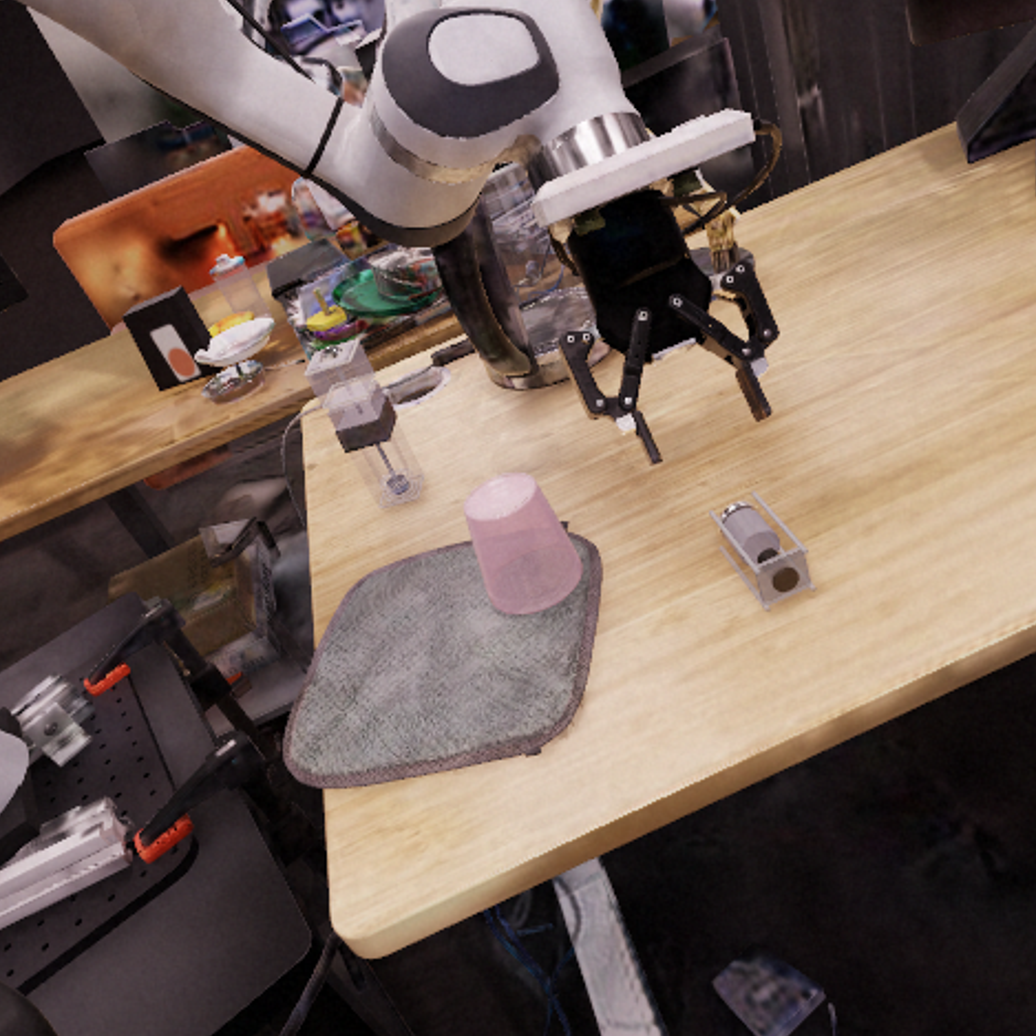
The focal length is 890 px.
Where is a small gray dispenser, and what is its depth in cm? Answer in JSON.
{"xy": [769, 577], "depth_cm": 56.1}
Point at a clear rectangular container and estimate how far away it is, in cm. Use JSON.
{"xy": [350, 396], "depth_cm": 76.9}
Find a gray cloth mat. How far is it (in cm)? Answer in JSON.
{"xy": [442, 646], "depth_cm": 64.8}
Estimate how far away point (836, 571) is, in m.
0.585
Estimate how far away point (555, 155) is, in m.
0.580
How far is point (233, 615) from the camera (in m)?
1.805
